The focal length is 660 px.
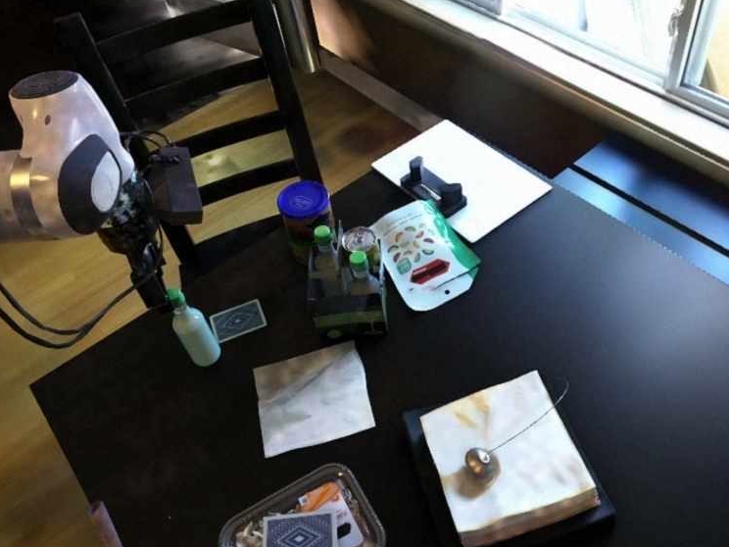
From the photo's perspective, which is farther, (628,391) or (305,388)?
(305,388)

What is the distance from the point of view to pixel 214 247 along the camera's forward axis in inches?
65.44

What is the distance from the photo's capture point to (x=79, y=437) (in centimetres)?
102.9

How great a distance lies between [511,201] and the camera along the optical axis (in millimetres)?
1220

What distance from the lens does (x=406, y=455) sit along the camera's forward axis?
0.937 m

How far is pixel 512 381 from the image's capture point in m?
0.878

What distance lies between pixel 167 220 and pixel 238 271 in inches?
15.86

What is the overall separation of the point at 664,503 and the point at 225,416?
24.68 inches

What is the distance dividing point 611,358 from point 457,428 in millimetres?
294

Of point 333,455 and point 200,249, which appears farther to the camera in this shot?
point 200,249

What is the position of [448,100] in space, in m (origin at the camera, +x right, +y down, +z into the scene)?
(0.297, -0.613, 2.349)

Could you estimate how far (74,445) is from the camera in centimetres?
102.1

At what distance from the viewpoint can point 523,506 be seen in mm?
780

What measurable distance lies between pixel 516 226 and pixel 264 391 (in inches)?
20.79

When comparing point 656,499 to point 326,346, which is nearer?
point 656,499

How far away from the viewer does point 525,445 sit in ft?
2.729

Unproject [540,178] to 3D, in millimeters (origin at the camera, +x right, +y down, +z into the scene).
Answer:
(335, -180, 1259)
